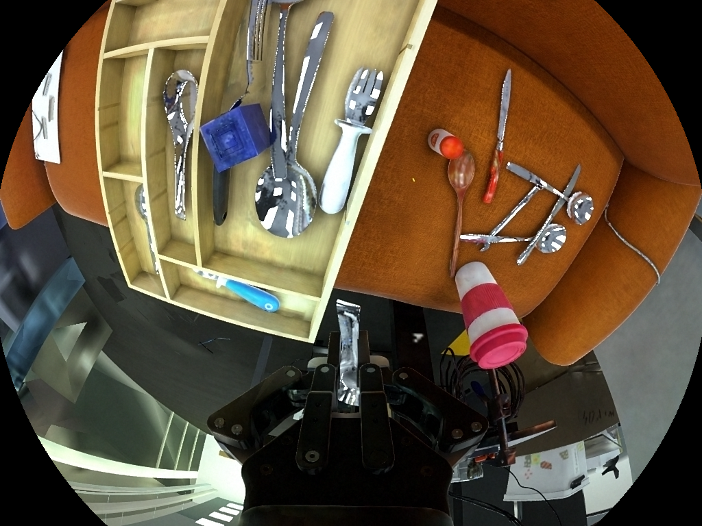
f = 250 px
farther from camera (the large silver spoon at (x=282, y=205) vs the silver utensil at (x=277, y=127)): the large silver spoon
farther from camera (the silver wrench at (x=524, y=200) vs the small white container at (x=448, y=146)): the silver wrench
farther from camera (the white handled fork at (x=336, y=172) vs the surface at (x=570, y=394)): the surface at (x=570, y=394)
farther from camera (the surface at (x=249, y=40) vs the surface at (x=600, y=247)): the surface at (x=600, y=247)
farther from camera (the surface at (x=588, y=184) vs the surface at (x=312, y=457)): the surface at (x=588, y=184)
